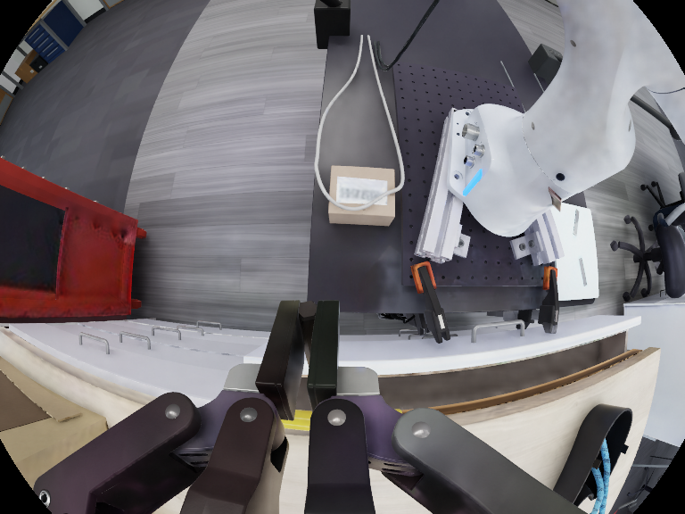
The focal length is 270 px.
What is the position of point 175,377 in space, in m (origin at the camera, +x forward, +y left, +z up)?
(0.334, 0.264, -0.191)

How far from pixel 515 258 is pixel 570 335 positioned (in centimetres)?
16.4

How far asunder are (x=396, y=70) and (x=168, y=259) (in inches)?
48.99

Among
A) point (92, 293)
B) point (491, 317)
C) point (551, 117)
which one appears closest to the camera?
point (551, 117)

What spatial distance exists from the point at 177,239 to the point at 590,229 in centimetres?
153.9

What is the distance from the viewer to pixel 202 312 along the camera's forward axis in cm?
108.9

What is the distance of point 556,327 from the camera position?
0.34 m

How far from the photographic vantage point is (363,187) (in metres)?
0.36

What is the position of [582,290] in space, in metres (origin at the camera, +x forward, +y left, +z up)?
(0.383, -0.486, -0.068)

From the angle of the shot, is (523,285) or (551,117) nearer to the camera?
(551,117)

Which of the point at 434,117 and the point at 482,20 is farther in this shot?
the point at 482,20

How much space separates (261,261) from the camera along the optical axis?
3.684 feet

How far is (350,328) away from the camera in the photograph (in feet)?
3.56

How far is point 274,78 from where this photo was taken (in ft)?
4.16

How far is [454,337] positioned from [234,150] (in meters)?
1.27

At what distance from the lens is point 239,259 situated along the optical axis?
3.686 ft

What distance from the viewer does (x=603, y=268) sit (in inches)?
44.22
